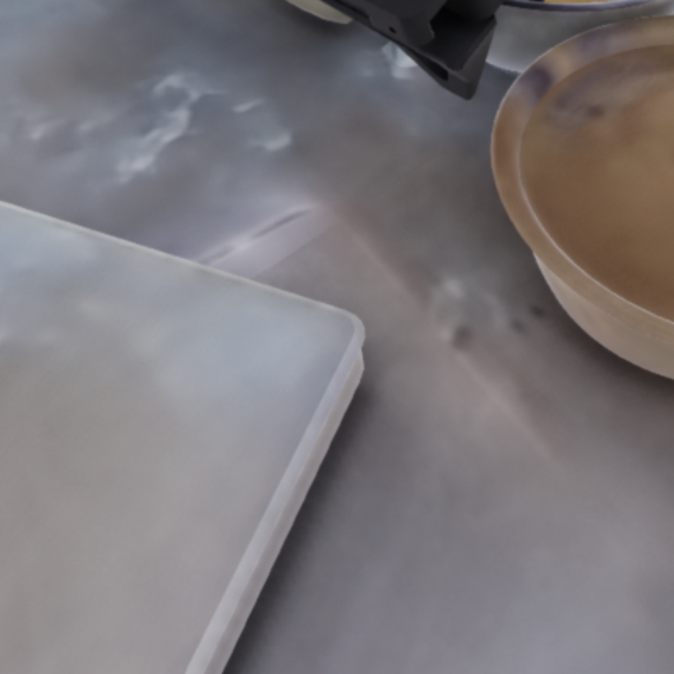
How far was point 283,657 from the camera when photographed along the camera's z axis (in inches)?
9.20

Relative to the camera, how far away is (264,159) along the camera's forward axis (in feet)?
1.108

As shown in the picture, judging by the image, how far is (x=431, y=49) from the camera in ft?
0.752

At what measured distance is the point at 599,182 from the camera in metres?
0.258

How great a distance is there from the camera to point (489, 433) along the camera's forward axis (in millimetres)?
262

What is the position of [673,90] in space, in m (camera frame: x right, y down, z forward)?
(0.125, -0.092, 0.279)

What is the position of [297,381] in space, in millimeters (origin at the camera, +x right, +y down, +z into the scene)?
(-10, 11, 229)

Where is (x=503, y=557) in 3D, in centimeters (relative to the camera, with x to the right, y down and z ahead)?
(4.9, 6.3, 24.2)

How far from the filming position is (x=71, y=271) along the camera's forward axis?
0.258 meters

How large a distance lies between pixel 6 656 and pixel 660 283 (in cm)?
19.7

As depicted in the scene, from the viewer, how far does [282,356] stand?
0.234 meters

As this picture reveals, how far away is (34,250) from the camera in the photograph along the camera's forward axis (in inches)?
10.40

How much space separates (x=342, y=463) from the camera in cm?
26.2
